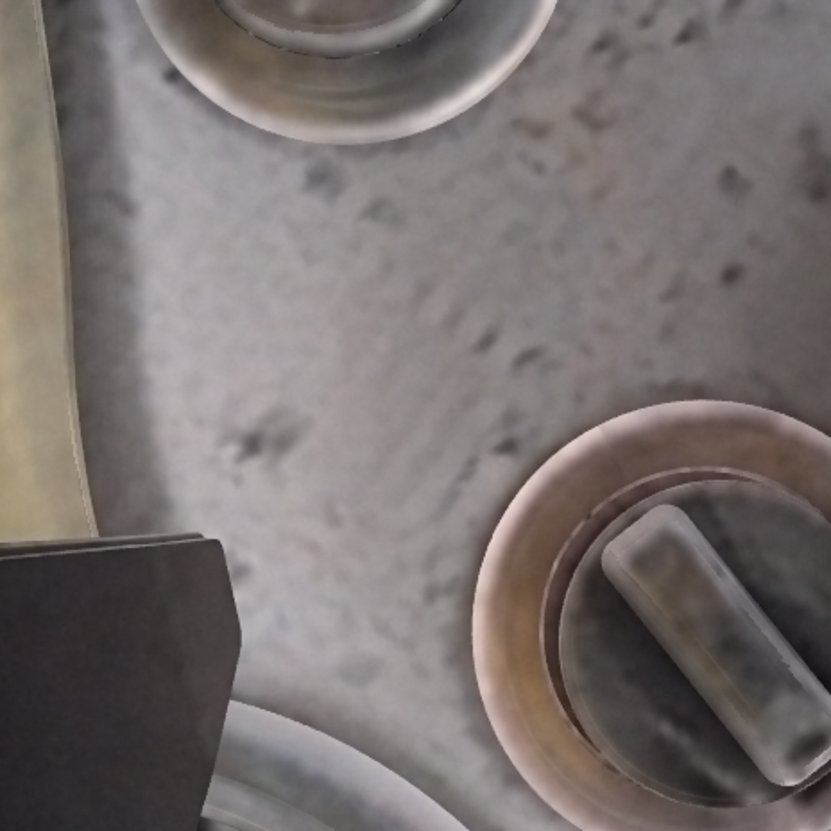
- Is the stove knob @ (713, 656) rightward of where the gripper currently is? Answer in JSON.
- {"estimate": true}
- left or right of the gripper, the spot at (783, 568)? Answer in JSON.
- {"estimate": "right"}
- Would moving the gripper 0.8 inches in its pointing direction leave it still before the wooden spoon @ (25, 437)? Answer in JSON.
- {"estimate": true}
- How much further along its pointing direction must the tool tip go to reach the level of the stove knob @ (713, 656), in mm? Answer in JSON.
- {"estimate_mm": 21}
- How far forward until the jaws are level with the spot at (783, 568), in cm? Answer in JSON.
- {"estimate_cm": 3.4}
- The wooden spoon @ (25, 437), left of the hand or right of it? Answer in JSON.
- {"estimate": "left"}
